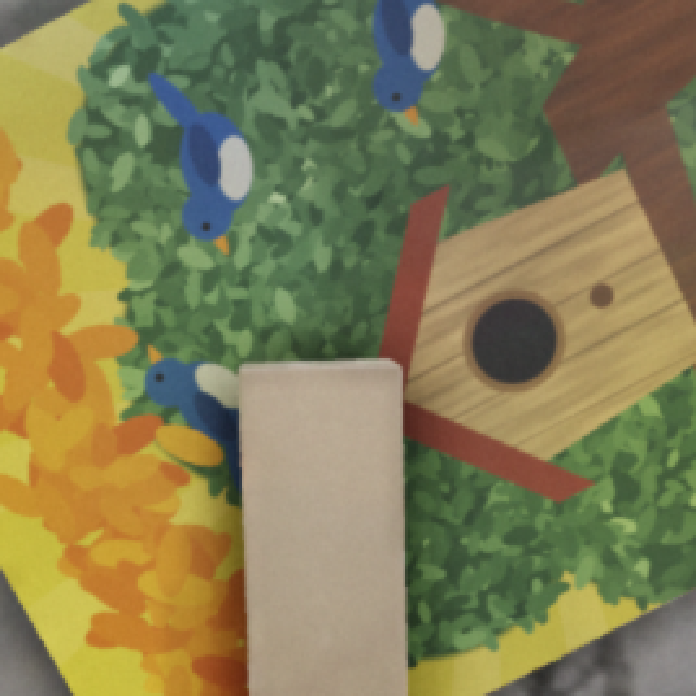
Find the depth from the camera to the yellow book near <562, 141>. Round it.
around 22 cm
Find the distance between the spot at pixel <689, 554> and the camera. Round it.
around 23 cm
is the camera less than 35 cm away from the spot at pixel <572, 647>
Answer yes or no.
yes
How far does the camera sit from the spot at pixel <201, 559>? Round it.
around 22 cm
